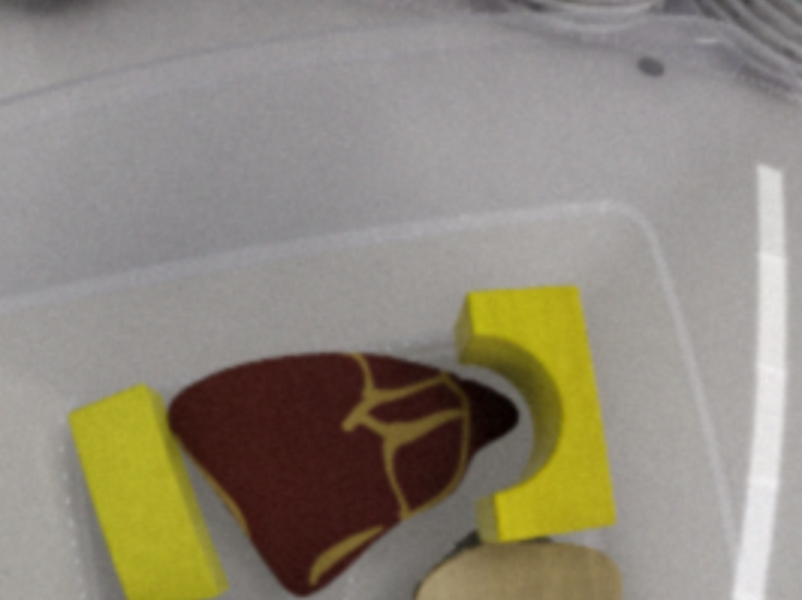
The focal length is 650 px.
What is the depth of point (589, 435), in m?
0.155
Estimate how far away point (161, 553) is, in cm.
15.5
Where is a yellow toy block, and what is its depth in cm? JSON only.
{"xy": [170, 517], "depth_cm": 15.8}
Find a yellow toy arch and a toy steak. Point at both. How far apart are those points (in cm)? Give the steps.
Yellow toy arch: pixel (520, 324), depth ≈ 16.2 cm
Toy steak: pixel (360, 423), depth ≈ 17.6 cm
Gap across the image ≈ 4.9 cm
Depth gap = 17.6 - 16.2 = 1.4 cm
Distance = √(gap across the image² + depth gap²) = √(4.9² + 1.4²) = 5.1 cm
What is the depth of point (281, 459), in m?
0.172
